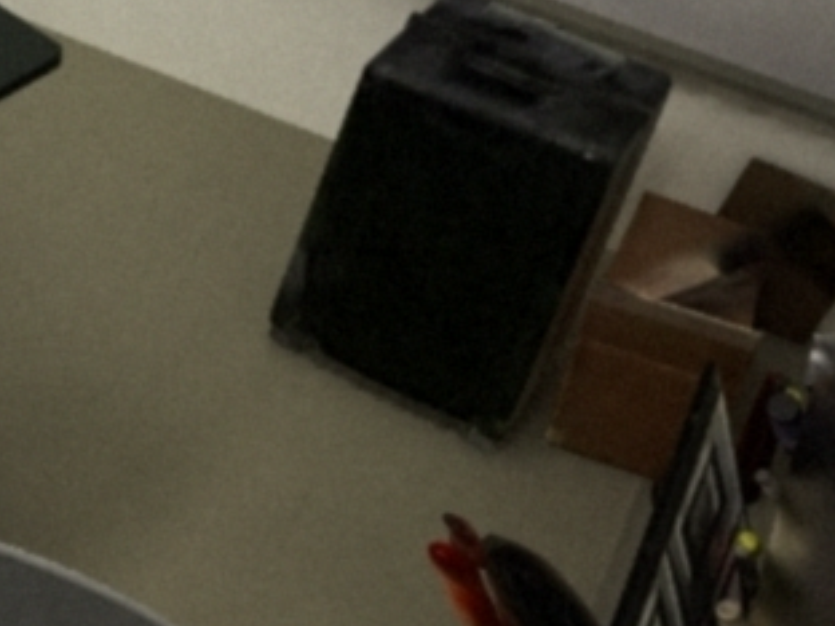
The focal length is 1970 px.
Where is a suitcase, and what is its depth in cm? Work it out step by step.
Position in the image: (469, 314)
Opposite edges: (386, 387), (543, 21)
Span in pixels = sqrt((543 - 386)**2 + (387 - 21)**2) = 398 px
Physical span ~ 68.3 cm
Depth = focal length * physical span / span in pixels = 1970 * 68.3 / 398 = 338.1 cm
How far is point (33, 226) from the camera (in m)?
3.683
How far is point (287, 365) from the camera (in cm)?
348.1
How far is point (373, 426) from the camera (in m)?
3.391
